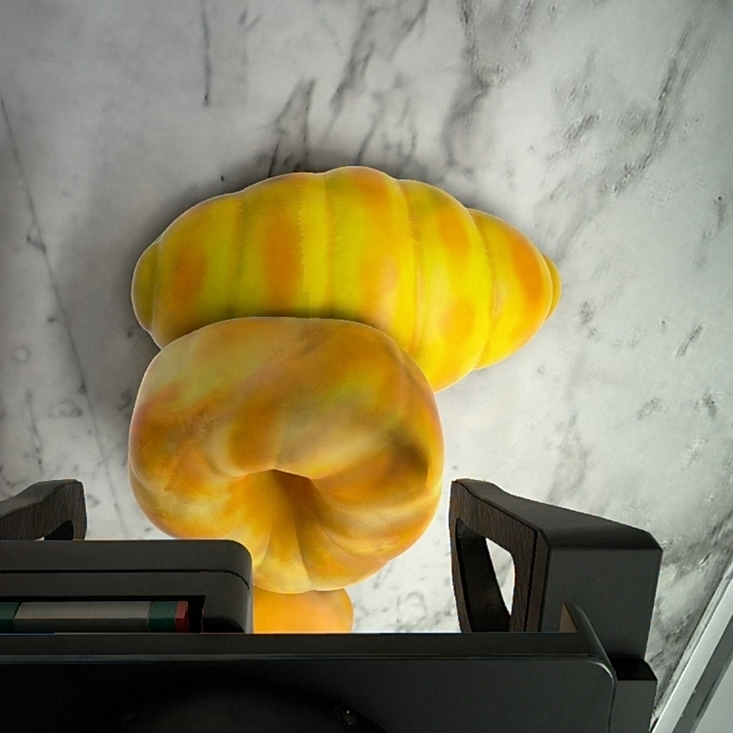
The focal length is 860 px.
Prompt: How deep is the spot at pixel (398, 481) relative to the fingertips, in the gripper's pointing direction?
Response: 0.3 inches more.

Prompt: State the up/down offset of the spot at pixel (644, 110) from the gripper's pointing line in the gripper frame.
Response: Should be 3.5 inches up.

Prompt: Which side of the fingers is the spot at pixel (398, 481) on, and how far over?
Response: 1.4 inches right, approximately.

Prompt: In gripper-forward terms, how far away is the spot at pixel (644, 110) from the tips?
Response: Roughly 3.5 inches ahead of the tips.

Prompt: Relative to my gripper, is the spot at pixel (644, 110) on the left or the right?
Response: Looks like right.

